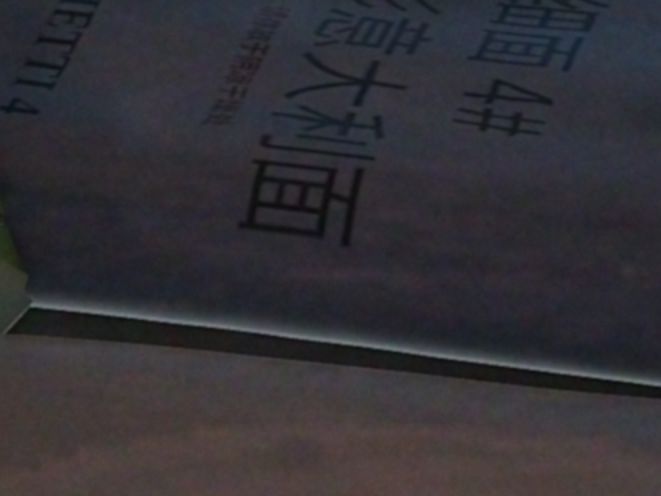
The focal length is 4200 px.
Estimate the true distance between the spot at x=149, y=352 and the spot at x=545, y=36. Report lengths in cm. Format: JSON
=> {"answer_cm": 7.6}
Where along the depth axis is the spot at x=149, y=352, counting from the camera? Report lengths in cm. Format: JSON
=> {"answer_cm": 41.8}
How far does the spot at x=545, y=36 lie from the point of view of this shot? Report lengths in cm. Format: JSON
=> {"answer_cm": 47.0}
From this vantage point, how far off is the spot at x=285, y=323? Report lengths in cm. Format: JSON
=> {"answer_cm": 44.5}
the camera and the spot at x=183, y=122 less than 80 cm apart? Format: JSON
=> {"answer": true}
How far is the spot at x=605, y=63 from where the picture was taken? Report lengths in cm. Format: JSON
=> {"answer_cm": 46.4}
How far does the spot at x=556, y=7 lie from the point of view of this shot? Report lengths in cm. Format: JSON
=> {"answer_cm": 47.7}
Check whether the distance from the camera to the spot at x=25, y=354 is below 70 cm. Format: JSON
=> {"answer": true}
